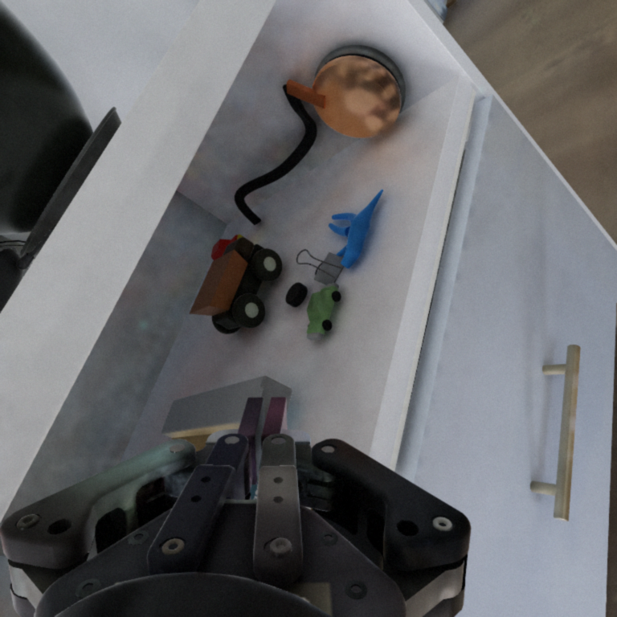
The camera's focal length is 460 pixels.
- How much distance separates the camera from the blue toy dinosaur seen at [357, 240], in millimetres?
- Depth: 375mm.
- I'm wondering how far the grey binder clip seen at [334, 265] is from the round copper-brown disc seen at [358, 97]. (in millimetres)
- approx 159mm
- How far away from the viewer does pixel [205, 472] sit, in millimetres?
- Pixel [205, 472] sits about 138mm away.
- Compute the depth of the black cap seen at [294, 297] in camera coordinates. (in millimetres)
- The camera is 416mm from the black cap seen at [294, 297].
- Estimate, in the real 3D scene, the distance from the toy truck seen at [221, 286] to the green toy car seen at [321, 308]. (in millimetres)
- It's about 128mm.
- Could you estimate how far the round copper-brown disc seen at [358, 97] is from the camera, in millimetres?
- About 417mm from the camera.
